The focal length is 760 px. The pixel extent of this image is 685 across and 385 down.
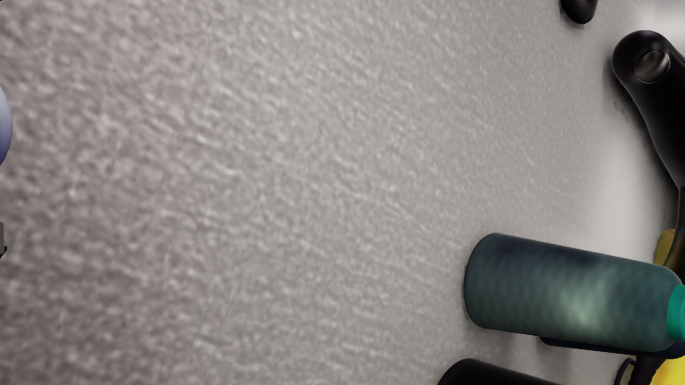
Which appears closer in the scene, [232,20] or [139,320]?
[139,320]

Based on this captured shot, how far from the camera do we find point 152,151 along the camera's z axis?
0.871 ft

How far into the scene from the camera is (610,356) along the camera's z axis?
57.6 centimetres

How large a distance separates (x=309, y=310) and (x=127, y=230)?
9.9 centimetres

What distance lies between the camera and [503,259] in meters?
0.405

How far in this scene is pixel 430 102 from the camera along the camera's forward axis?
38.4 cm

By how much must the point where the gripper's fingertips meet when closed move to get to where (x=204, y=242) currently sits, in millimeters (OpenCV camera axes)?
(28, 32, 135)

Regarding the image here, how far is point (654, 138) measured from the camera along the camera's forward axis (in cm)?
58.2

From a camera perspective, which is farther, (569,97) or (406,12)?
(569,97)

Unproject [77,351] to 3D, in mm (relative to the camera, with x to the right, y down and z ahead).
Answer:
(-87, 52, 250)

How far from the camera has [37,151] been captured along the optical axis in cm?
23.5

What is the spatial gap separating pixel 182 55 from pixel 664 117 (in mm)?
394

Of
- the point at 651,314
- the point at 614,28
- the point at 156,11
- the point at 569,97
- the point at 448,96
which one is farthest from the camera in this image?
the point at 614,28

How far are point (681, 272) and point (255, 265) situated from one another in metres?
0.423

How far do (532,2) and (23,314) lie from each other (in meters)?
0.337

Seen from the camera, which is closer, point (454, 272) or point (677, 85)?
point (454, 272)

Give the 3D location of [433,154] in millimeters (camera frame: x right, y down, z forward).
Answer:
(47, -19, 389)

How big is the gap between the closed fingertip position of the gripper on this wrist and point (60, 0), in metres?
0.099

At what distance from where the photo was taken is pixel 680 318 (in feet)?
1.154

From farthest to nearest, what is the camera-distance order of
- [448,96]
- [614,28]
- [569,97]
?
[614,28] → [569,97] → [448,96]

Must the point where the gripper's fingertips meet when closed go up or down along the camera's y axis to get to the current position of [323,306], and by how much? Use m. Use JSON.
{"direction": "down", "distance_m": 0.064}

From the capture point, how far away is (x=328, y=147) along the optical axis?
0.331m

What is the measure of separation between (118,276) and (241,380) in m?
0.074

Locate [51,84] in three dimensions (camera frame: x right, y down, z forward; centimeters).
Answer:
(-9.1, -3.4, 23.7)

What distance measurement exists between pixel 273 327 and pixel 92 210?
0.098m

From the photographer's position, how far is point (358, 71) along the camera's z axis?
0.342 metres
